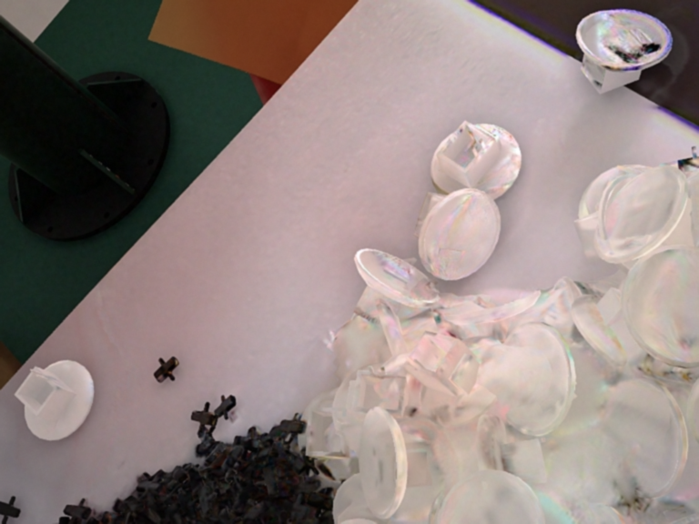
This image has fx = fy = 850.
spatial distance the black cross @ (167,371) to point (364,430): 10 centimetres.
deeper of the white plastic disc cap @ (496,163) and point (101,243): Point (101,243).
depth of the black cross @ (167,371): 33 centimetres.
3D distance between the white plastic disc cap @ (496,163) and point (573,85): 4 centimetres.
depth reading for point (555,426): 24 centimetres.
